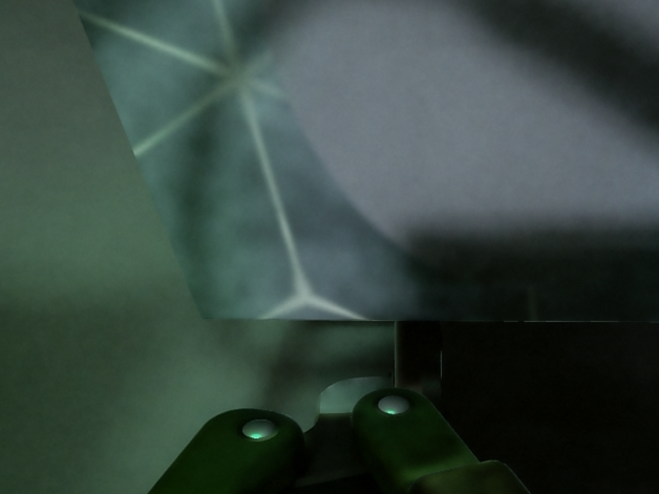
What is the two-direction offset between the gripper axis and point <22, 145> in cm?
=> 13.9 centimetres left, 1.6 centimetres up
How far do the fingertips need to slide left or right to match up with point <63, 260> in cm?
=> 11.2 centimetres left
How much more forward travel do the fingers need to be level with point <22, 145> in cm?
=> ~8.6 centimetres
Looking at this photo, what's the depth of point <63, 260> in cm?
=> ~21.2 centimetres
